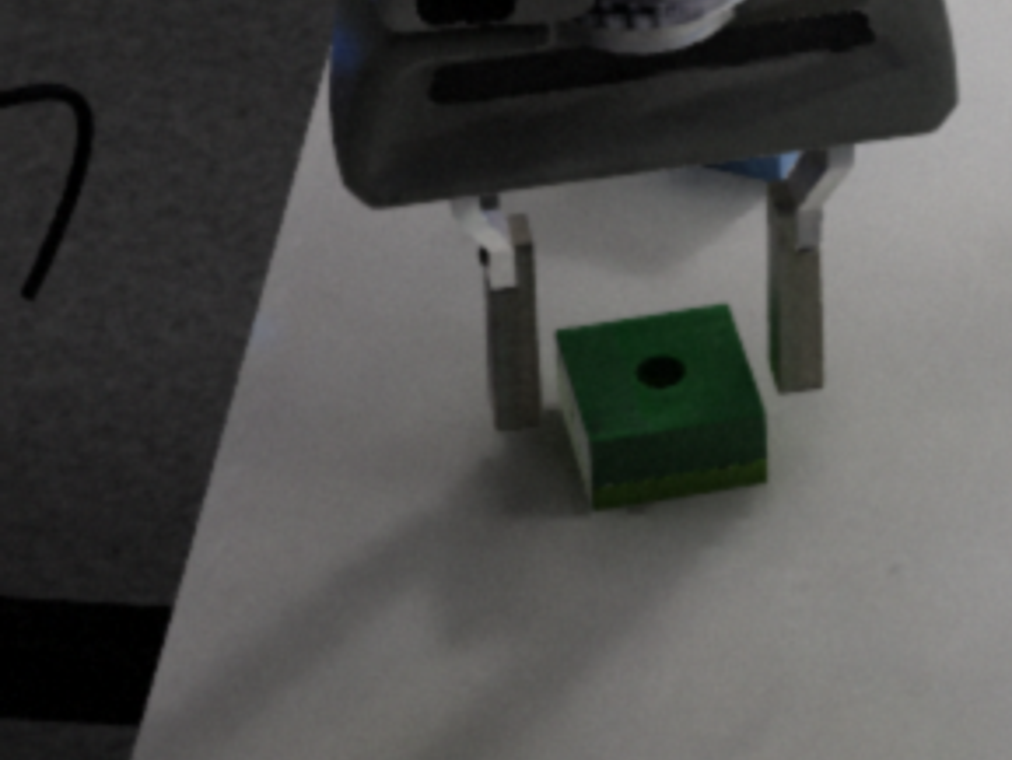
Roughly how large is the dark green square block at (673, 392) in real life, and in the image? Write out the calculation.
Real span ~ 6.1 cm
Opposite edges: (574, 409), (756, 379)
Span in the image = sqrt((756 - 574)**2 + (409 - 379)**2) = 184 px
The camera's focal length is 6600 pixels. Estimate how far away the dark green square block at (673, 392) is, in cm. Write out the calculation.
Distance from the camera = focal length * real span / span in the image = 6600 * 6.1 / 184 = 218.8 cm
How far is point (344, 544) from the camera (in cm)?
216.7
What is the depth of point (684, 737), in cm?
209.4
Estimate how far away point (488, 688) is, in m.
2.11
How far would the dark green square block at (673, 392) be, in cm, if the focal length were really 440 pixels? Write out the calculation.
Distance from the camera = focal length * real span / span in the image = 440 * 6.1 / 184 = 14.6 cm
